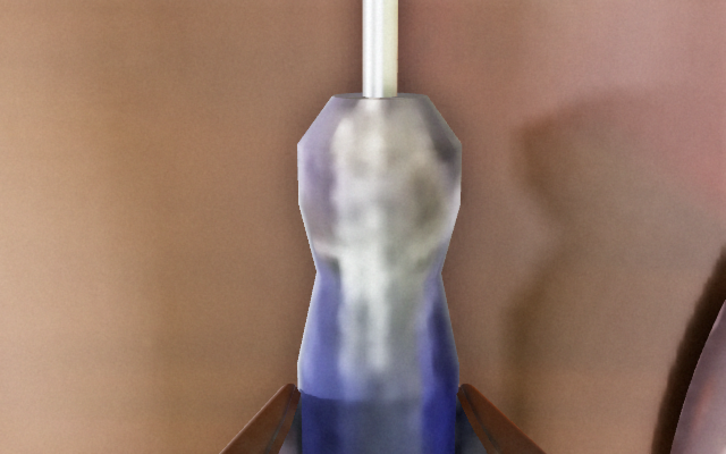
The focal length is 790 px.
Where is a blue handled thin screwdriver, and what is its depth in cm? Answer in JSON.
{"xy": [376, 307], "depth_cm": 9.7}
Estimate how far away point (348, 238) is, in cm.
9.4
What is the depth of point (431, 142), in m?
0.093
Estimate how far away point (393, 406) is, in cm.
9.8
